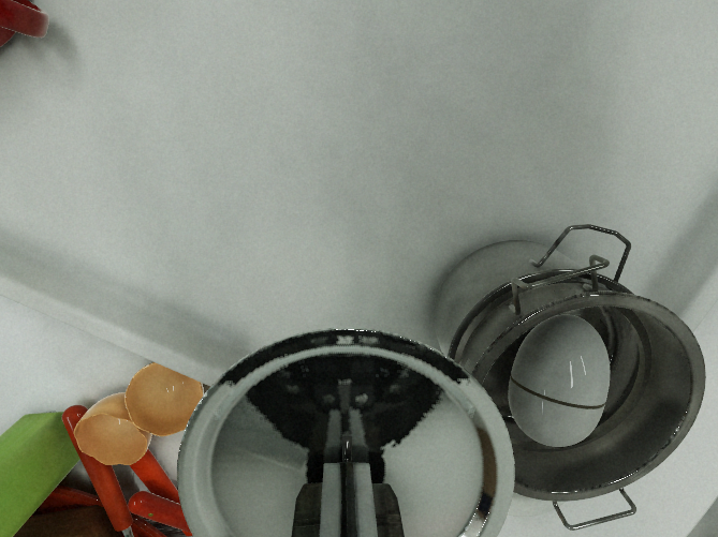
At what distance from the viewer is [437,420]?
0.14 metres

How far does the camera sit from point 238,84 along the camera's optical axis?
0.25 meters

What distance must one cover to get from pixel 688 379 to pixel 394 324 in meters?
0.14

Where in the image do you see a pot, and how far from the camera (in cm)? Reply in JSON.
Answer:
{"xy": [530, 259], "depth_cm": 22.9}

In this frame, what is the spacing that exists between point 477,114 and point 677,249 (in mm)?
136

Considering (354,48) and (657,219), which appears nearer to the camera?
(354,48)

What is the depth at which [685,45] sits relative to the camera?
0.802ft

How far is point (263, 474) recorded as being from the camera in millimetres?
142

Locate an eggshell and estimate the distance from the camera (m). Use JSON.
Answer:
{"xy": [113, 421], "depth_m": 0.310}

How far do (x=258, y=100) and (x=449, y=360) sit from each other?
0.18m

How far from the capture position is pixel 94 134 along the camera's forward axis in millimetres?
260

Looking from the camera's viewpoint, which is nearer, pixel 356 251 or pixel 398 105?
pixel 398 105

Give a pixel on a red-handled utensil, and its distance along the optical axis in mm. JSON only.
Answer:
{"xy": [176, 518], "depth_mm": 309}

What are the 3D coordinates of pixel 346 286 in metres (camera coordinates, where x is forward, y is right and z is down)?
(0.284, -0.008, 0.011)

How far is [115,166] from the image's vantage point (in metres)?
0.27

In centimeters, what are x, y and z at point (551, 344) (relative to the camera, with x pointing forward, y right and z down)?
(20.7, 8.1, 3.2)

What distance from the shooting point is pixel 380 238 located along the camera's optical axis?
10.84 inches

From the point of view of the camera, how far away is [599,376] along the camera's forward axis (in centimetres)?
20.2

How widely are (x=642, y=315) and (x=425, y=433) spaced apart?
12.6 centimetres
